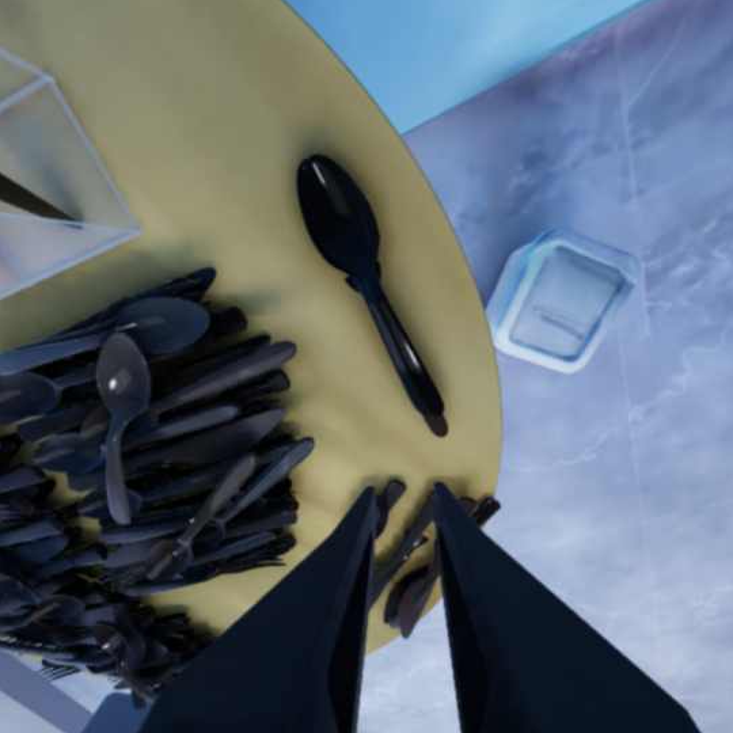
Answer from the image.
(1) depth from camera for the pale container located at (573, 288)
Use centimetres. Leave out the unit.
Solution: 57.7
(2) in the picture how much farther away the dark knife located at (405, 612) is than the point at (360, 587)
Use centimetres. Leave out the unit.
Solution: 14.1
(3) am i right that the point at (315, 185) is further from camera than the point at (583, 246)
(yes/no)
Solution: no
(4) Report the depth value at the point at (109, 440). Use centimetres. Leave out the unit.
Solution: 16.8
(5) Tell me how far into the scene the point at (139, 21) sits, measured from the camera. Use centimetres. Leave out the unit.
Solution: 13.9
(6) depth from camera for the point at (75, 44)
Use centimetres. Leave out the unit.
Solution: 14.4
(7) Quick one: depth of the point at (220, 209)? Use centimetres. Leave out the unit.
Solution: 15.7
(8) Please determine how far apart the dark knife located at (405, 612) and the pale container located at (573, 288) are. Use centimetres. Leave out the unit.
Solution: 64.0
